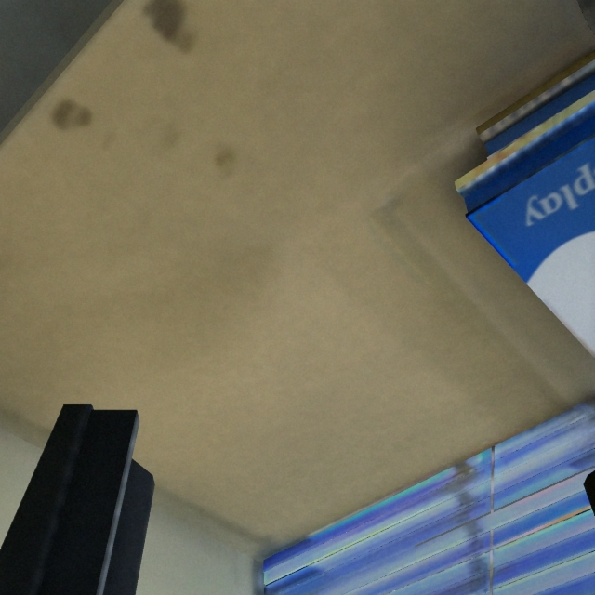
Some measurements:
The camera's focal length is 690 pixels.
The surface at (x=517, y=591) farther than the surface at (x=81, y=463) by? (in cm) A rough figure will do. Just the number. 17
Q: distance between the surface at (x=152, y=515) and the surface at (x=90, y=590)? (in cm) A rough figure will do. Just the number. 28
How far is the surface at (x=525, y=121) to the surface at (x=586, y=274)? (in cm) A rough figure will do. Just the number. 5
